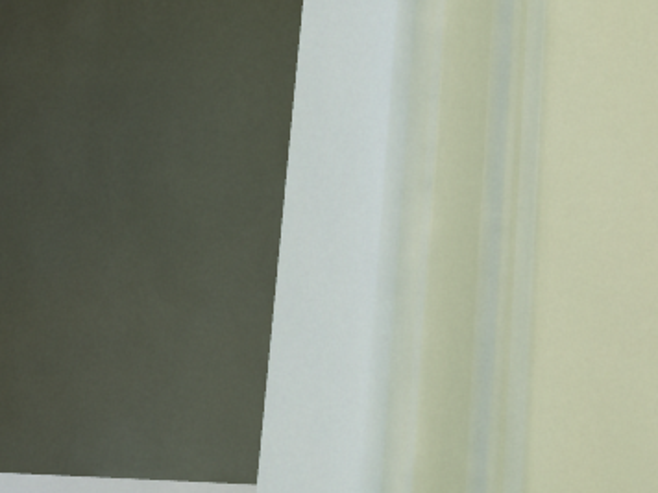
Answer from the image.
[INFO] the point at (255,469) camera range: 77.9 cm.
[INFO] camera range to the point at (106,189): 82.9 cm.
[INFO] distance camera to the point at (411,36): 15.9 cm.
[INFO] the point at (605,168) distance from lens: 17.2 cm.
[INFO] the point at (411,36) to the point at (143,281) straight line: 65.9 cm.
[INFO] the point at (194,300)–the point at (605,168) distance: 64.2 cm.
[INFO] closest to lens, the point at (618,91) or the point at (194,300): The point at (618,91).
